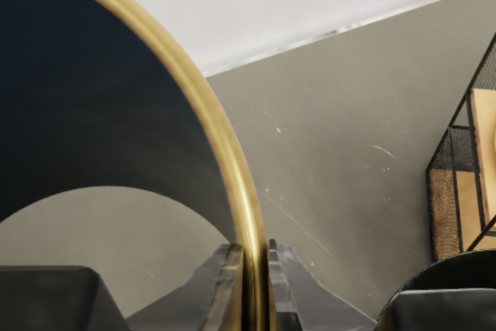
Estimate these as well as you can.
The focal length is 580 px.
Is the gap between the fingertips and the wooden rack at <494, 209> smaller than 0.3 metres?
A. Yes
B. No
B

